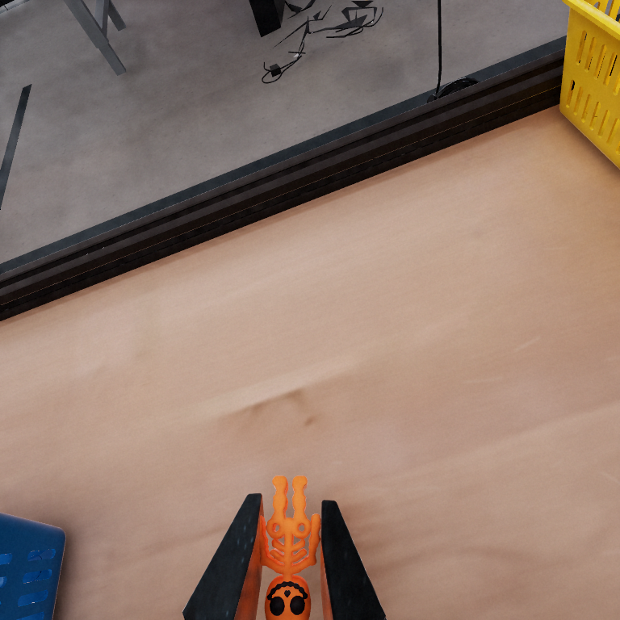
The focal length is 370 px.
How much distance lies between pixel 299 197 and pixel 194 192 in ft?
4.86

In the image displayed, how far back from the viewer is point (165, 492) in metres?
0.17

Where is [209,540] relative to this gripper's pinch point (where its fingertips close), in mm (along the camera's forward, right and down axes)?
(46, -36, 38)

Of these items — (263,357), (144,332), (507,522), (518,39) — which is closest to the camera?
(507,522)

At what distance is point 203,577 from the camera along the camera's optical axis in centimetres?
8.2

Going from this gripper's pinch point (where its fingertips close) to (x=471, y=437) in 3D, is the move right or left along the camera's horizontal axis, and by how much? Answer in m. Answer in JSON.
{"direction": "right", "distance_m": 0.071}

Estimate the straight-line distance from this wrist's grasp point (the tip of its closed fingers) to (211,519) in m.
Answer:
0.07

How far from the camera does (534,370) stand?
0.15 metres

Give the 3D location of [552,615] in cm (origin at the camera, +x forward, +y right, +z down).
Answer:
(12.0, 7.8, 9.9)

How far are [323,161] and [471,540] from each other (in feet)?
0.63

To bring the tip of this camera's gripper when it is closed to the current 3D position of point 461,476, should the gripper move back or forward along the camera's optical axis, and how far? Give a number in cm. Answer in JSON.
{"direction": "forward", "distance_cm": 3.5}

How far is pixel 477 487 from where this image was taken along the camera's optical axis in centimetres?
14.0

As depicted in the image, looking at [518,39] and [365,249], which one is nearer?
[365,249]

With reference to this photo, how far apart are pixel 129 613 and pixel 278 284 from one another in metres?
0.16

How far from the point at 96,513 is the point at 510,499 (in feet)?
0.58

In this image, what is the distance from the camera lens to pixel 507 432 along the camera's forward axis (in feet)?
0.48

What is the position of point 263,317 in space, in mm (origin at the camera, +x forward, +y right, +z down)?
(199, -25, 4)

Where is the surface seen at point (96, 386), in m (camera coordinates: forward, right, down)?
(0.204, -0.118, 0.042)

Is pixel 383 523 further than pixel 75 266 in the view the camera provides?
No

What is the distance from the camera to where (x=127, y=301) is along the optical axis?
228 mm

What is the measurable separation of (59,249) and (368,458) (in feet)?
6.11

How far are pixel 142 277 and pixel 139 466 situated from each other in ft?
0.37

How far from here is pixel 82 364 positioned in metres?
0.21

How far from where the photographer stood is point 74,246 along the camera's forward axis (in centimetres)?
23.3

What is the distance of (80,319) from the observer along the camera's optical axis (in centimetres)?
23.0

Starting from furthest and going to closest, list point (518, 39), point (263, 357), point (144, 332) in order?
1. point (518, 39)
2. point (144, 332)
3. point (263, 357)

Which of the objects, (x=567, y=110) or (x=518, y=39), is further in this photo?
(x=518, y=39)
